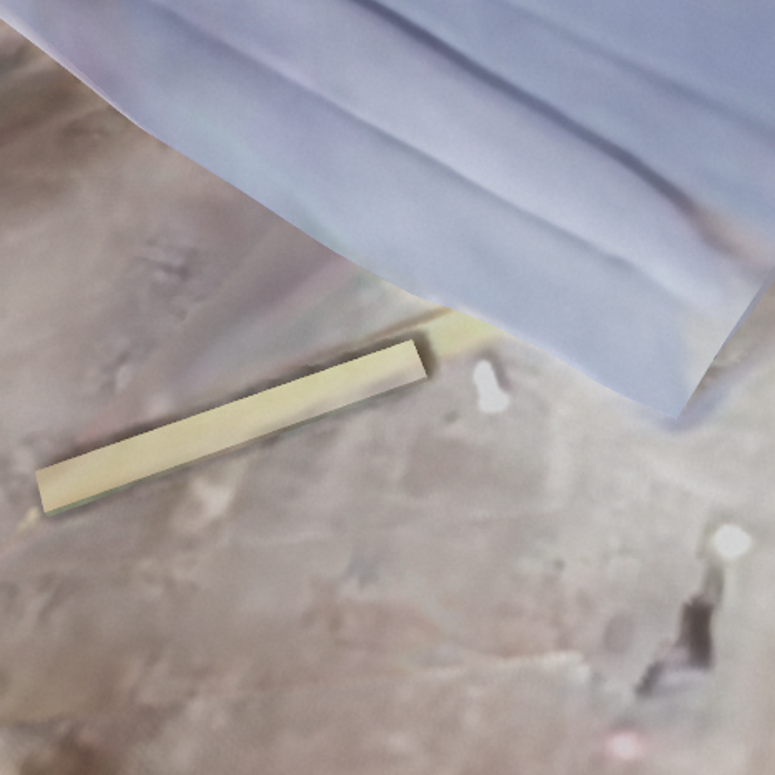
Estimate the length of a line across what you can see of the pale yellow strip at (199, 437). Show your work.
Actual span ≈ 18.3 cm
Edge pixels: (40, 494), (419, 359)
Span in the image = sqrt((419 - 40)^2 + (494 - 359)^2) = 402 px
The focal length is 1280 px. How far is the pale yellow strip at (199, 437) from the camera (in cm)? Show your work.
Depth = focal length * actual span / span in the image = 1280 * 18.3 / 402 = 58.3 cm
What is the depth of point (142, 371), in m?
0.616
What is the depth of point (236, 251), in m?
0.650
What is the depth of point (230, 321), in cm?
63.0
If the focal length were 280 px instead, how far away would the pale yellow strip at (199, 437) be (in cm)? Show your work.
Depth = focal length * actual span / span in the image = 280 * 18.3 / 402 = 12.7 cm
